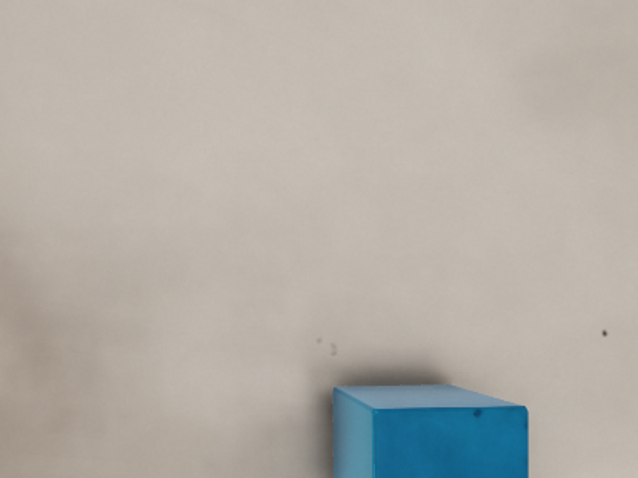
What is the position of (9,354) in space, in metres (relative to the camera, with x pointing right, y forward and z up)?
(-0.126, 0.179, -0.046)

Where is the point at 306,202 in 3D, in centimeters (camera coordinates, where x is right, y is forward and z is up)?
(-0.9, 21.9, 1.3)

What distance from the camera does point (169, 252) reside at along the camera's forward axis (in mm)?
202

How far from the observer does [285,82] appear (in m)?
0.223

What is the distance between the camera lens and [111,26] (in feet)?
0.686

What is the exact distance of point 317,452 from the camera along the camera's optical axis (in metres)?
0.205

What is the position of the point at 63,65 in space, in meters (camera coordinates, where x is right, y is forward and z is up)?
(-0.106, 0.202, 0.070)

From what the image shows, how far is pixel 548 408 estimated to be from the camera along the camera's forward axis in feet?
0.759

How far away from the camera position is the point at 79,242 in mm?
193

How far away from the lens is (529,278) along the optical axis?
23.7 centimetres

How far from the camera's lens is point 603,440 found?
23.5 centimetres

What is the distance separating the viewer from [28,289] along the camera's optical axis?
18.5cm

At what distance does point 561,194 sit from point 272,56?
0.132m
